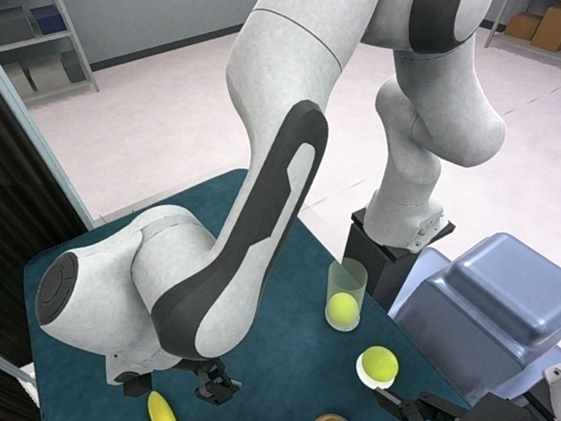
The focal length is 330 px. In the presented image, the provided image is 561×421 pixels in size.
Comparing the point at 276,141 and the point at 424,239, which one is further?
the point at 424,239

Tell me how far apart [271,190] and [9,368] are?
4.729 feet

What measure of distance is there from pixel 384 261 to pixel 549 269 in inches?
14.33

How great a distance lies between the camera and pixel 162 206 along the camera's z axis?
14.34 inches

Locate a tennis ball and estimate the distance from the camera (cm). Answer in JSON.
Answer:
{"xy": [385, 368], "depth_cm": 62.8}

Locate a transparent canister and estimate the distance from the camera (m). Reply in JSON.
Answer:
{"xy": [348, 303], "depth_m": 0.654}

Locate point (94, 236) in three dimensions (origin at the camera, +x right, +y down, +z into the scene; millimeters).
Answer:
(-522, 74, 896)

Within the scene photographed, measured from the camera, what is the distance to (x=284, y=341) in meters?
0.718

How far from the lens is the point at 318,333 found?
73.2 centimetres

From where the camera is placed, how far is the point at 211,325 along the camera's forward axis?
0.272 meters

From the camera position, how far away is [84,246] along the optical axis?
2.865 feet

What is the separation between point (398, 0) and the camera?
13.48 inches

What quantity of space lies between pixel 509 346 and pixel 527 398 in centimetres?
14.2

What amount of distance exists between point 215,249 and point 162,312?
0.224 feet

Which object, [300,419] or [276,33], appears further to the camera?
[300,419]

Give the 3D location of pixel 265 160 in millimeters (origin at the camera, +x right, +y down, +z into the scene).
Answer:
(-13, -42, 279)

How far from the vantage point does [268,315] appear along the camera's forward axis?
0.755m

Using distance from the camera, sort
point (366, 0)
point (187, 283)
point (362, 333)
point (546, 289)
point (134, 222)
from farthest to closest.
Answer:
point (546, 289), point (362, 333), point (134, 222), point (366, 0), point (187, 283)

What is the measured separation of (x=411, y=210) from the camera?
0.785 meters
